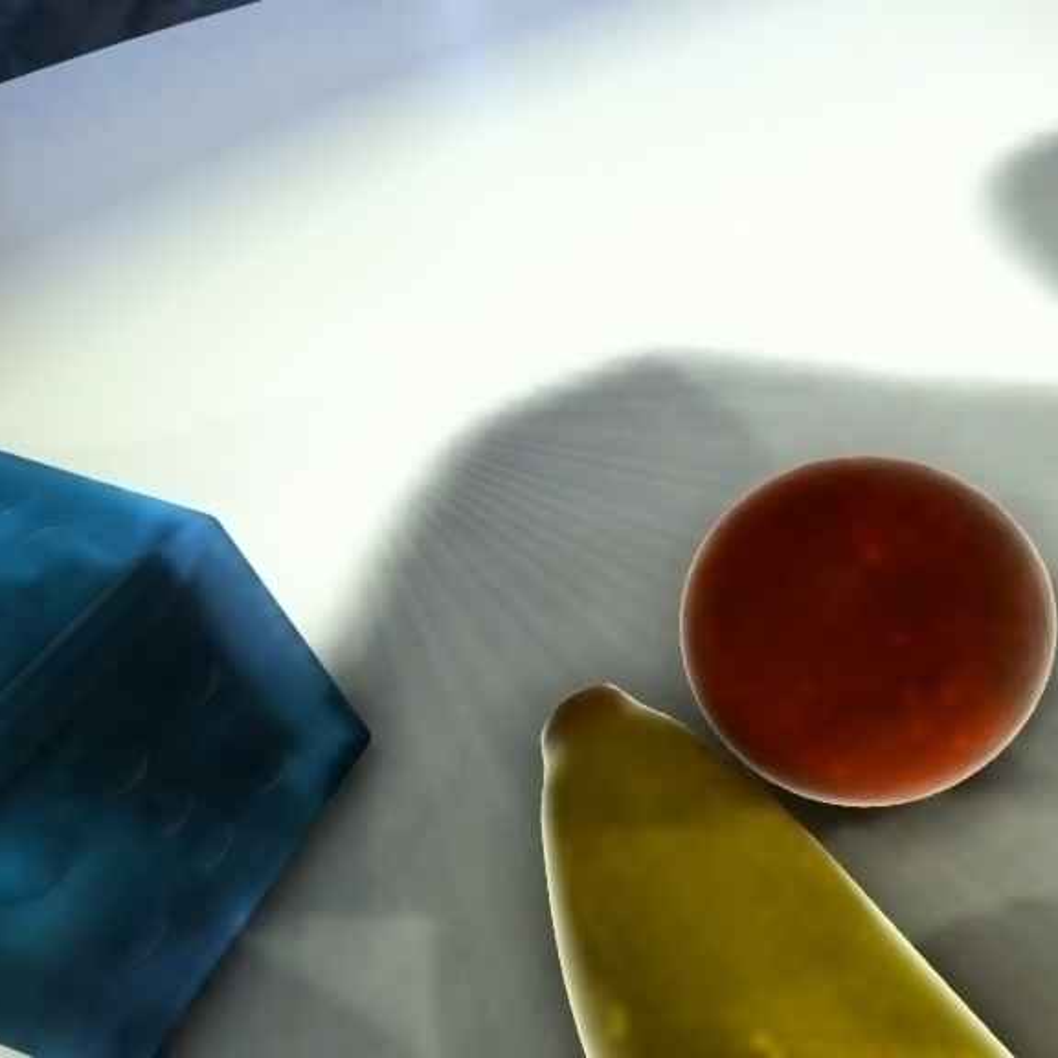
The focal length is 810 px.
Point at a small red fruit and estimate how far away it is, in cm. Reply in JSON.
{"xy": [878, 641], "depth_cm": 9.1}
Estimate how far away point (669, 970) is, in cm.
7.5
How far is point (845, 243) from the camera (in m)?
0.213
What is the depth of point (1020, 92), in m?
0.256
